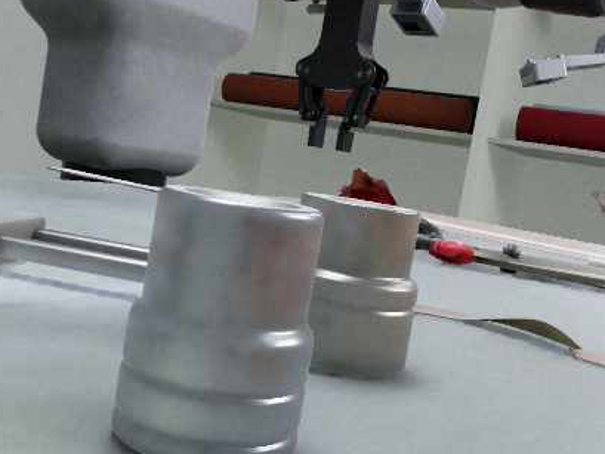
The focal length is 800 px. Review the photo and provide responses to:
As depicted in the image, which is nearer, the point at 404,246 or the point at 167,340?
the point at 167,340

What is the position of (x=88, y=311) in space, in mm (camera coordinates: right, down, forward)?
(-64, 25, 238)

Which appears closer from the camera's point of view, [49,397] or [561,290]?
[49,397]

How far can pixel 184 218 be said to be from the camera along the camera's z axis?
13.6cm

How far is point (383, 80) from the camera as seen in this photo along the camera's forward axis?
71.1 centimetres

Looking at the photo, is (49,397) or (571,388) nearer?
(49,397)

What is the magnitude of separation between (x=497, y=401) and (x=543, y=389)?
1.14 inches

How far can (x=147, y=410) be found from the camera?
137 mm

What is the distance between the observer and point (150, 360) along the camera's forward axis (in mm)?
137

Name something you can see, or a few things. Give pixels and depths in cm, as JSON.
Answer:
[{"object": "dark red scrap", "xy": [360, 181], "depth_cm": 77.0}, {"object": "silver metal cylinder", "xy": [197, 360], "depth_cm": 13.4}]

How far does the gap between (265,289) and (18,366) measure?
7.2 cm

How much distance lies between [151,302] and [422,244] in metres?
0.43

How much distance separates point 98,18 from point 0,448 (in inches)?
31.48

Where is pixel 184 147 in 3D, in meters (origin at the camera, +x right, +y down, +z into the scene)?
(-0.146, -0.098, 0.980)

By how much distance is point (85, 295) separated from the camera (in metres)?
0.26

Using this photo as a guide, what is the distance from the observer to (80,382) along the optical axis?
173mm

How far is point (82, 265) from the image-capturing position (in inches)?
10.52

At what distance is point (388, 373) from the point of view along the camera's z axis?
0.22 m
